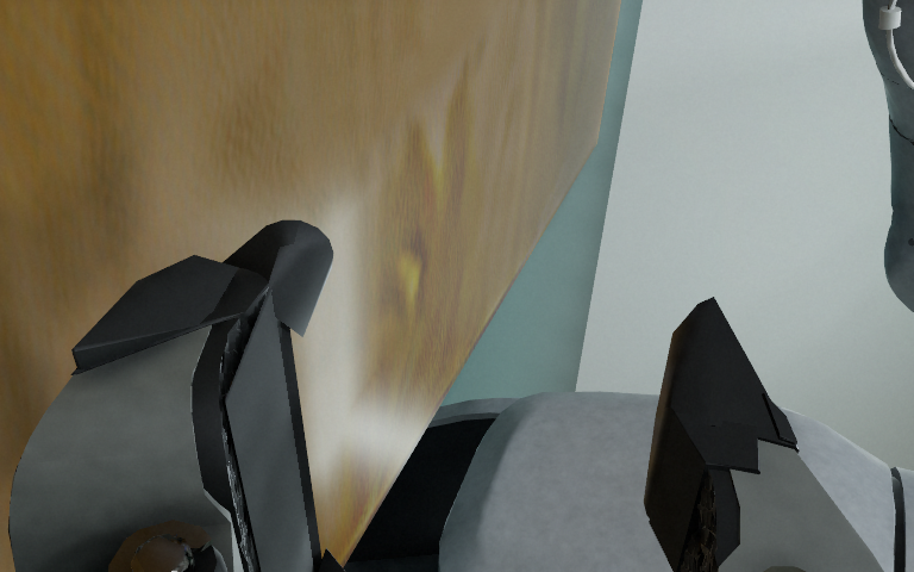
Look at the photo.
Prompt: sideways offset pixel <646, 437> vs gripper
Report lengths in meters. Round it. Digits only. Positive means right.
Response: 0.09

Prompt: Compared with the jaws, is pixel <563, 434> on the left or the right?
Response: right

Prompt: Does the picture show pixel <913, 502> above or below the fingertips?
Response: below

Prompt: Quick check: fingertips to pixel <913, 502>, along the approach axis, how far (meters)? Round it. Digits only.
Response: 0.17

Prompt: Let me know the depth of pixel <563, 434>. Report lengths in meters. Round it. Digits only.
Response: 0.47

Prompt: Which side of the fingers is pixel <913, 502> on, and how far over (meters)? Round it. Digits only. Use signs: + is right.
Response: 0.20

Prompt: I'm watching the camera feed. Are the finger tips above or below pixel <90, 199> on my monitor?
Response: below

